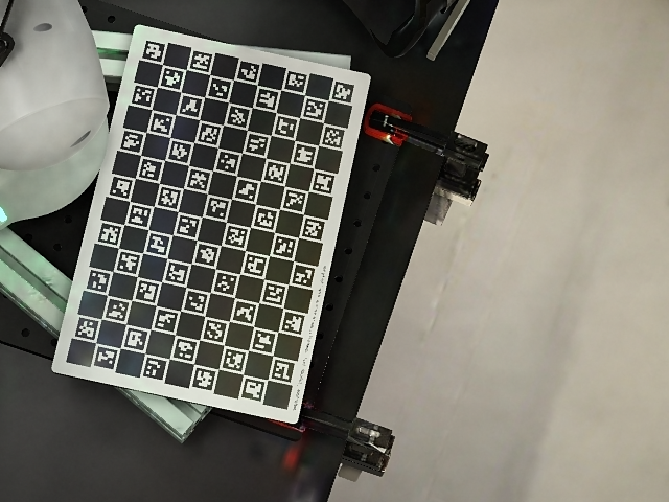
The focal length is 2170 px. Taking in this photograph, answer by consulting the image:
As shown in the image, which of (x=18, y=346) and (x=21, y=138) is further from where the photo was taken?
(x=18, y=346)

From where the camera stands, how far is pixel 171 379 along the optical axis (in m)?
1.726

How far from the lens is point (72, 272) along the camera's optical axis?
5.873ft

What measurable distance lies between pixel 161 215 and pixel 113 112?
12.0 cm

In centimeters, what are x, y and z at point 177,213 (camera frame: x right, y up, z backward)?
(-12.8, 3.0, -176.0)

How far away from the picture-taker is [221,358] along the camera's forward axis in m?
1.733

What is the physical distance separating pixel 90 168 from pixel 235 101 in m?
0.134

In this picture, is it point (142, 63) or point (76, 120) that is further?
point (142, 63)

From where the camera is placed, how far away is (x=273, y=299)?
174.8cm

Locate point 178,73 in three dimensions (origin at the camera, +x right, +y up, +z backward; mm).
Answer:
(-129, 146, -1790)

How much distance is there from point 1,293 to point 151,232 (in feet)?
0.450

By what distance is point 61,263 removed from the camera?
1791 millimetres

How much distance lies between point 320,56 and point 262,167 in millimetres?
110

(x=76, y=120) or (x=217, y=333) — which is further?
(x=217, y=333)

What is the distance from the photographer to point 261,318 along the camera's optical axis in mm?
1743

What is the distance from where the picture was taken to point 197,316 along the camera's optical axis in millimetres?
1740

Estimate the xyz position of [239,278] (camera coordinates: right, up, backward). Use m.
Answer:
(-0.076, -0.022, -1.750)

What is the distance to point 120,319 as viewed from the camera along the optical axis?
173.6 centimetres

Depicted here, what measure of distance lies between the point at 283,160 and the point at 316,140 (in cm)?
3.2

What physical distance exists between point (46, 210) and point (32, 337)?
0.107m

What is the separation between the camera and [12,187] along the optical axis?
168.6 cm
